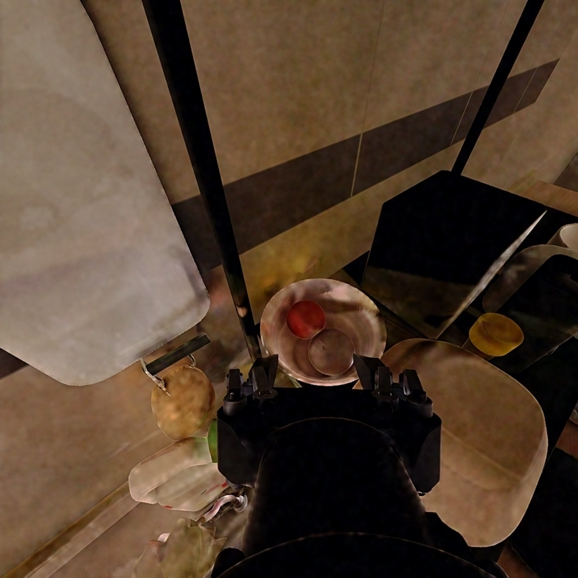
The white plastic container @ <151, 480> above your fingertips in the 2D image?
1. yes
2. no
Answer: 2
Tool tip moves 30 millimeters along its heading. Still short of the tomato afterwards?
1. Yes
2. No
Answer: 1
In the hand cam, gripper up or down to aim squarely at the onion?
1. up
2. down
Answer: 2
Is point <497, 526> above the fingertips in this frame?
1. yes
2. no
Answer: 2
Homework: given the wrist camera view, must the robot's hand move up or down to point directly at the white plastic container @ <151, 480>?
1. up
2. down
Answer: 2
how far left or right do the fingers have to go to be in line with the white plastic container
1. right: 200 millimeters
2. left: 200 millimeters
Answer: 2
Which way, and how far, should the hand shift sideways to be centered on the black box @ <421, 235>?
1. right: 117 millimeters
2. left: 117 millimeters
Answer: 1
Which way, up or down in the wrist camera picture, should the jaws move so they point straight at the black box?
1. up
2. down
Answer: 1
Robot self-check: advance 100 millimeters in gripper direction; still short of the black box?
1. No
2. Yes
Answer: 1
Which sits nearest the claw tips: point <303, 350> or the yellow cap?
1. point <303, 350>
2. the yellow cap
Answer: 1
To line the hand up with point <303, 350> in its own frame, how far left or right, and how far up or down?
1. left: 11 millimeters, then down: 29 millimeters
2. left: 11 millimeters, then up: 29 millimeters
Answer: 1
